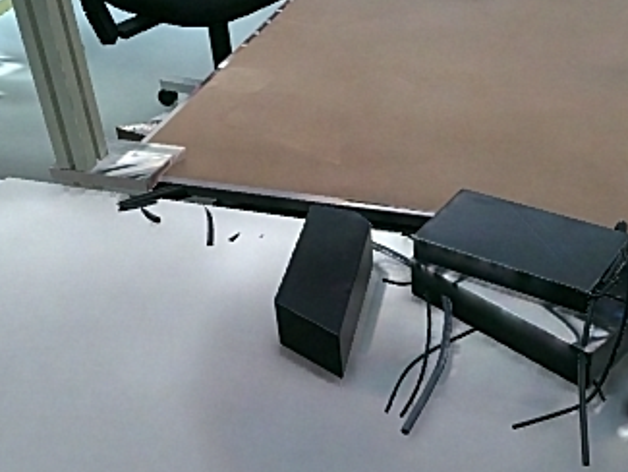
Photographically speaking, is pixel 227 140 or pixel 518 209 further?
pixel 227 140

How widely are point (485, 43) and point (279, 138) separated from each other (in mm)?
323

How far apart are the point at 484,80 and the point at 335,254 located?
1.362ft

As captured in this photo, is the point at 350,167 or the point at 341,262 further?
the point at 350,167

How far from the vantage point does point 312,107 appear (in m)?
1.101

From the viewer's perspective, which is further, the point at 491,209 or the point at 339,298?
the point at 491,209

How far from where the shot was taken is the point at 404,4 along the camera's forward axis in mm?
1333

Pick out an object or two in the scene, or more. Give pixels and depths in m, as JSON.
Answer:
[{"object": "big adapter", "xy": [335, 296], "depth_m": 0.751}]

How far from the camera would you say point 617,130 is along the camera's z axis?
995mm

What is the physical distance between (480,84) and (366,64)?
150 millimetres

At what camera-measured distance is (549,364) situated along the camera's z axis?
720 mm

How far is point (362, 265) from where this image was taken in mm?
797

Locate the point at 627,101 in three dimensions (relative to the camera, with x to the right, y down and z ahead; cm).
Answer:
(33.7, -14.4, 104.5)

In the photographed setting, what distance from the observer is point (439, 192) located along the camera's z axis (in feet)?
3.044

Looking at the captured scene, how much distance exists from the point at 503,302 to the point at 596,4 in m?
0.678

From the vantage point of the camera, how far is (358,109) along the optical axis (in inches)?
42.80

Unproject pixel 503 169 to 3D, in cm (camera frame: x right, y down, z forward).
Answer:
(18.6, -6.5, 95.2)

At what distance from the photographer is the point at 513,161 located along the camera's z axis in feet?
3.159
